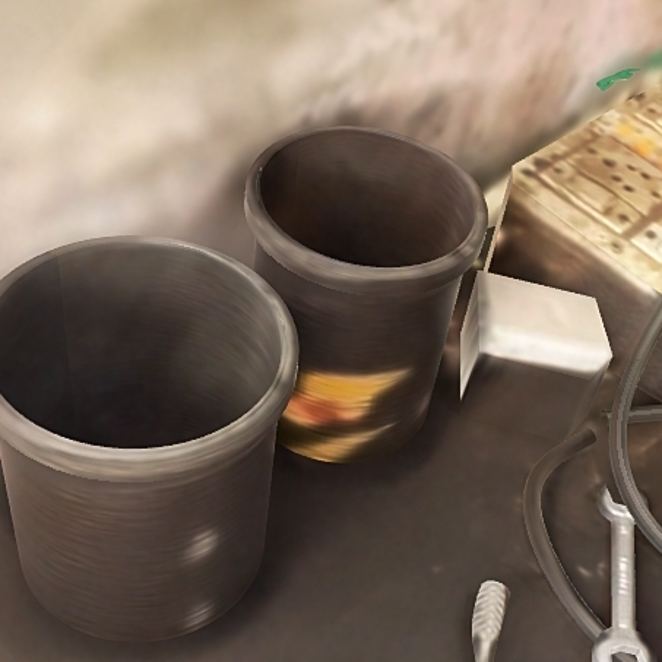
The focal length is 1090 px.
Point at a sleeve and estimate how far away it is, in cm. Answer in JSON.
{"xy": [143, 542], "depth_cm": 37.7}
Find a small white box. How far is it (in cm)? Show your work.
Pixel: (539, 344)
Edges: (515, 429), (550, 287)
Size in pixels = √((550 − 515)² + (429 − 287)²) = 146 px
True size ≈ 7.3 cm
Distance = focal length × true size ÷ size in pixels = 1090 × 7.3 ÷ 146 = 54.5 cm
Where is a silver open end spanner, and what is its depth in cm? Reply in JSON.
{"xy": [626, 623], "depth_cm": 46.1}
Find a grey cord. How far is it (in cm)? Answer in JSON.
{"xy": [643, 518], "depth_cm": 49.9}
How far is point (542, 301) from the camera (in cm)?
53.5
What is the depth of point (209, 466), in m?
0.351
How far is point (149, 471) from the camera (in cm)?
34.0
